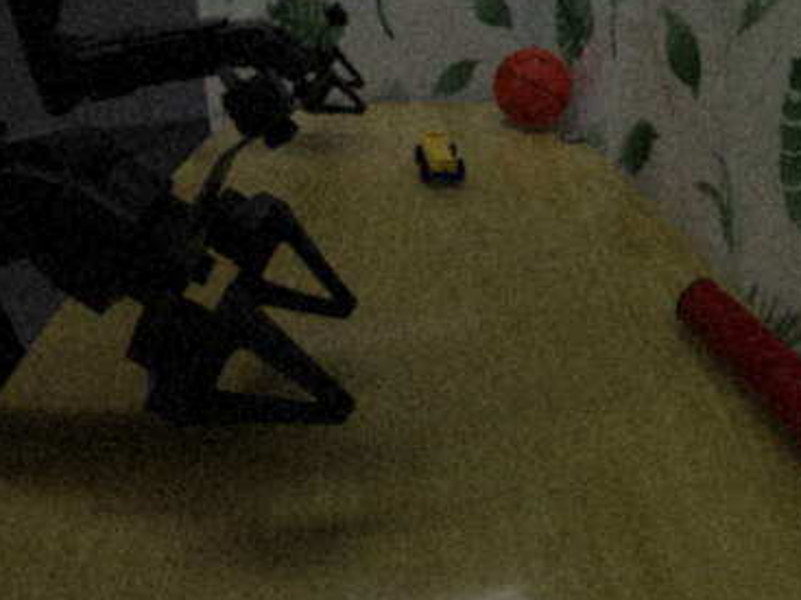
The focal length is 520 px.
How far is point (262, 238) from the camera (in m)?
0.295
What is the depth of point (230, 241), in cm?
24.0
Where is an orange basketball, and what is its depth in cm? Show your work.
Location: (527, 99)
Edge pixels: (493, 87), (571, 87)
Apparent size = 571 - 493 = 78 px
True size ≈ 12.3 cm
Depth = focal length * true size / apparent size = 520 * 12.3 / 78 = 82.0 cm
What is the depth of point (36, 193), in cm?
18.0
